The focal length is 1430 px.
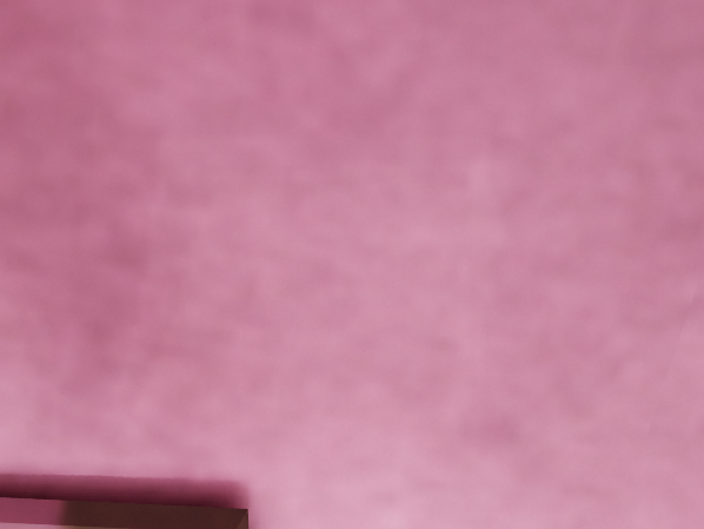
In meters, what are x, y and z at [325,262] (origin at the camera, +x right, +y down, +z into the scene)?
(-0.002, 0.000, 0.115)

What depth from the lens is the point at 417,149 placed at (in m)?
0.112

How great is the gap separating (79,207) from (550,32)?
39 millimetres

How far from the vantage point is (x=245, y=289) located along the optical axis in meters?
0.115

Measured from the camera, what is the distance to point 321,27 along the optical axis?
109 mm

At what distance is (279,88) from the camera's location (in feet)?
0.361

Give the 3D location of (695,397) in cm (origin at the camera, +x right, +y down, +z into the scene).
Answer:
(2.9, 1.1, 12.2)

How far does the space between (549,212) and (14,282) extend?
0.142ft

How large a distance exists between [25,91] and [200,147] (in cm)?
1.4

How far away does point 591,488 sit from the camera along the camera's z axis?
124 mm

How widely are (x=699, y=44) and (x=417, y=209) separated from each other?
2.5 centimetres

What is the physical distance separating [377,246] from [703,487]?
0.119ft

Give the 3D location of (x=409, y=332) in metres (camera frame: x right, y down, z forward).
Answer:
(0.005, 0.006, 0.118)

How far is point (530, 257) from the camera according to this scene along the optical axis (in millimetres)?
116

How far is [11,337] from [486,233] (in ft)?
0.130

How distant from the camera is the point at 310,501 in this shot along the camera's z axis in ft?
0.402

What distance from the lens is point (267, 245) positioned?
114 mm

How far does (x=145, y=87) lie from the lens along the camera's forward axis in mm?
109
